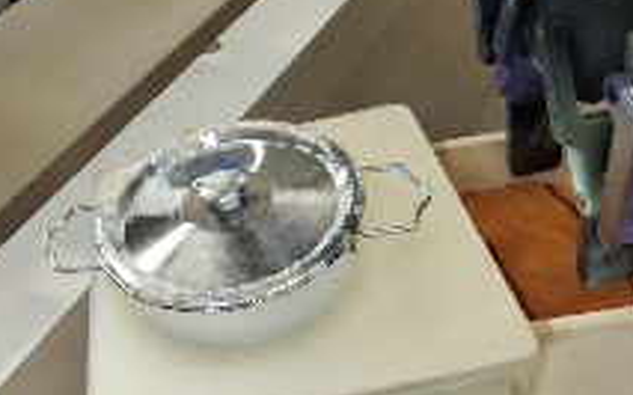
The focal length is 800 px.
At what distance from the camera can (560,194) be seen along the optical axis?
0.38 m

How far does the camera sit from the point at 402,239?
0.31 metres

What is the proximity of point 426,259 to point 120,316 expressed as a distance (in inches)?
4.54

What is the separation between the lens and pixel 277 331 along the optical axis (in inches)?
10.69

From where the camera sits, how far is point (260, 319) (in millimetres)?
265

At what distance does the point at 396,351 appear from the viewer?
271 millimetres

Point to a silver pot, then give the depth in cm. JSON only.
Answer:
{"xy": [301, 313], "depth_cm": 27.2}

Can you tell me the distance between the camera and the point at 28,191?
33.6cm

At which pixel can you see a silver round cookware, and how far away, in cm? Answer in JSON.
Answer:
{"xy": [170, 206], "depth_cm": 29.2}

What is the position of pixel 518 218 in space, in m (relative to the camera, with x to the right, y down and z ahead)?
(0.087, 0.008, 0.363)

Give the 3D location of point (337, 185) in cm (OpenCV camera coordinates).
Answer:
(0.7, -0.5, 29.3)

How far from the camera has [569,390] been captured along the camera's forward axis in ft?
1.03

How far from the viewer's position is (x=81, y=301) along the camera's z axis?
0.46m

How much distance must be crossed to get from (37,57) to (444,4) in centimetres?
35.5
